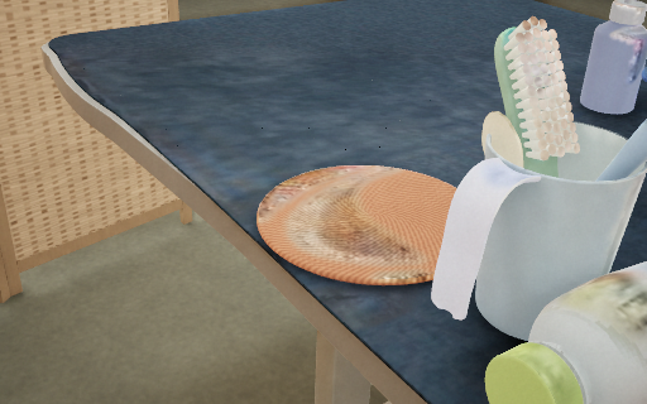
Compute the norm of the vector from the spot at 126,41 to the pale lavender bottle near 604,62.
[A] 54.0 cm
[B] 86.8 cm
[A] 54.0 cm
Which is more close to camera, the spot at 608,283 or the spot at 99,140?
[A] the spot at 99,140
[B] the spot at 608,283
[B] the spot at 608,283
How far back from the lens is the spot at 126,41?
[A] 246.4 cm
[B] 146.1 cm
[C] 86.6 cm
[C] 86.6 cm
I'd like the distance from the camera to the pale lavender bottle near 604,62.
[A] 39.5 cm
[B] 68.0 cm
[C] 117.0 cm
[B] 68.0 cm
